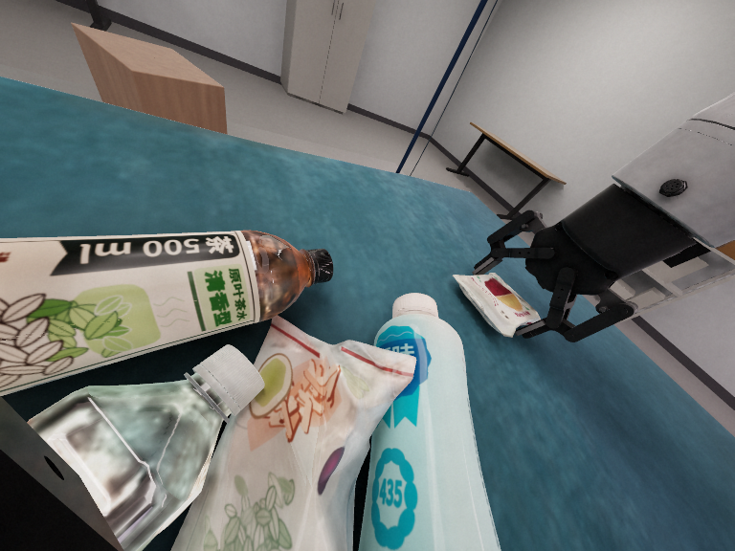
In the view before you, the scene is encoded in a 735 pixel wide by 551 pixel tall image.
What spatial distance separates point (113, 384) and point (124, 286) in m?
0.07

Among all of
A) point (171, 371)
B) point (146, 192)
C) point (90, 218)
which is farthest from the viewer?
point (146, 192)

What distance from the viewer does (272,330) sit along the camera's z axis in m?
0.16

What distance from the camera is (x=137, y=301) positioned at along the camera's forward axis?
9.7cm

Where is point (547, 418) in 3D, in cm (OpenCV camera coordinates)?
(18.7, 14.8, 22.0)

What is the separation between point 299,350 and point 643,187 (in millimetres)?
276

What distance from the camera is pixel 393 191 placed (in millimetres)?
430

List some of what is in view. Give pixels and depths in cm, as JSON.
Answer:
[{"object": "tea drink bottle", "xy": [198, 293], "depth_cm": 11.0}, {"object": "white square snack packet", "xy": [495, 291], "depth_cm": 29.3}]

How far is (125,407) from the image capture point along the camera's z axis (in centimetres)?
7.8

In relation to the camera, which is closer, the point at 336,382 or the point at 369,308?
the point at 336,382

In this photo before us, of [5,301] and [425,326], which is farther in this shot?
[425,326]

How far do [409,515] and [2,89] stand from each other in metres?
0.49

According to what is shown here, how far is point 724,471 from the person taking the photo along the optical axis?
28.0 centimetres

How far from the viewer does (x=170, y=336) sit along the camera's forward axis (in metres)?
0.11

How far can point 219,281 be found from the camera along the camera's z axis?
115 millimetres

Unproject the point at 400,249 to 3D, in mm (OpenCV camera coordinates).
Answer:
(48, -38, 310)

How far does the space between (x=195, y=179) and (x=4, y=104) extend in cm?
16.7

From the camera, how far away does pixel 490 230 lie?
1.676ft
